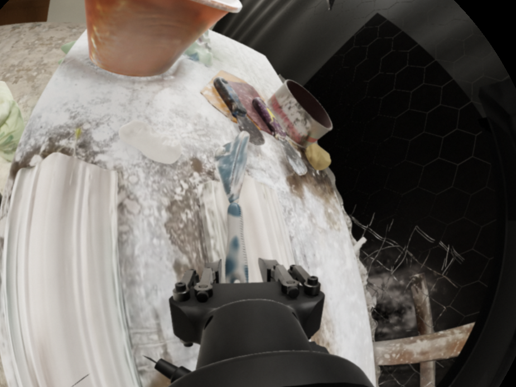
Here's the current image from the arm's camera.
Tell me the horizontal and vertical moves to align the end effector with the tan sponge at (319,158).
20 cm to the right, 17 cm up
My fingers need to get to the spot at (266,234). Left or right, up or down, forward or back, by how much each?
3 cm to the right, 2 cm up, 3 cm forward
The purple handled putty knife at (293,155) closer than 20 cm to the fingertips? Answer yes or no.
no
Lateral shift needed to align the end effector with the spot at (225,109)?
2 cm to the left
